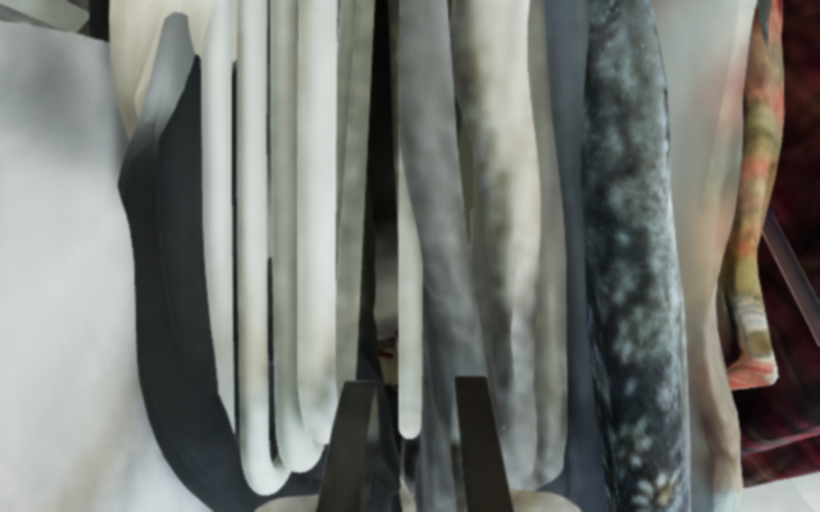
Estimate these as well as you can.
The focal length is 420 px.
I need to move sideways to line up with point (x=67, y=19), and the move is 10.2 centimeters left.
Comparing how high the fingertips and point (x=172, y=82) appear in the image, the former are lower.
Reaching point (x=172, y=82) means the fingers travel 5.6 centimeters left, 6.7 centimeters up and 3.4 centimeters forward.
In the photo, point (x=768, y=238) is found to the right of the gripper.
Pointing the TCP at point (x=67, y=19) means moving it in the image up.
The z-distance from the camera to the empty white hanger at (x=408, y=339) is 12.4 centimeters.
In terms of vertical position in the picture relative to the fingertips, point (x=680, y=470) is further down.
